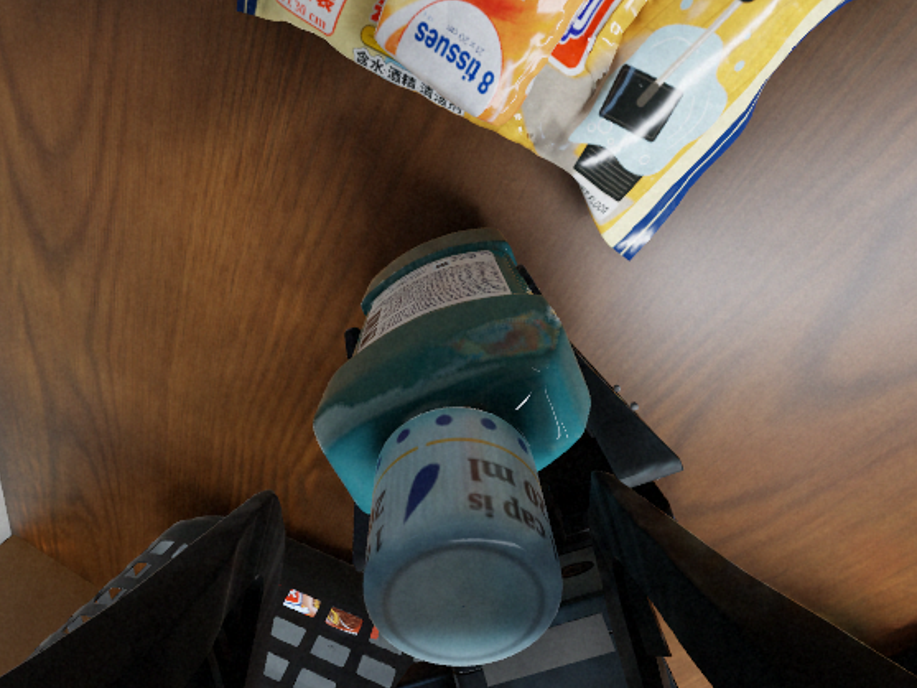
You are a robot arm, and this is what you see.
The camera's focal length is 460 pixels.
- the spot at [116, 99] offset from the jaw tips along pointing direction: 8.9 inches
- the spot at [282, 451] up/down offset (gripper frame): 7.0 inches down
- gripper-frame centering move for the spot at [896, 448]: 9.2 inches right, 3.2 inches down
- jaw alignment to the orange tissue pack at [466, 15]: 0.5 inches right, 4.1 inches up
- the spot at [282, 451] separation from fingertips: 12.6 inches
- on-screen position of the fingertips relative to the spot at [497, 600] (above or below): above
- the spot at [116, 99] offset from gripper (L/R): 7.3 inches left
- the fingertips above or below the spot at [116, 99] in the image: below
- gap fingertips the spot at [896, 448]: 10.8 inches
